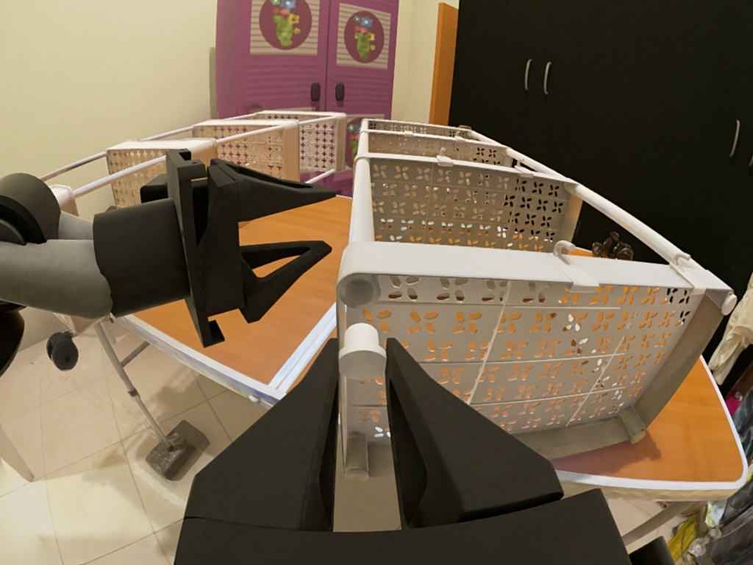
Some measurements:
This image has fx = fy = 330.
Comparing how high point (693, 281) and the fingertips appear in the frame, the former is higher.
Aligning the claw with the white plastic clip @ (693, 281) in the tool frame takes 229 millimetres right and 1 millimetre up.
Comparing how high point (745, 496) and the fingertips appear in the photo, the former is lower.
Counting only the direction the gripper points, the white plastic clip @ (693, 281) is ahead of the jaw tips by 33 millimetres.
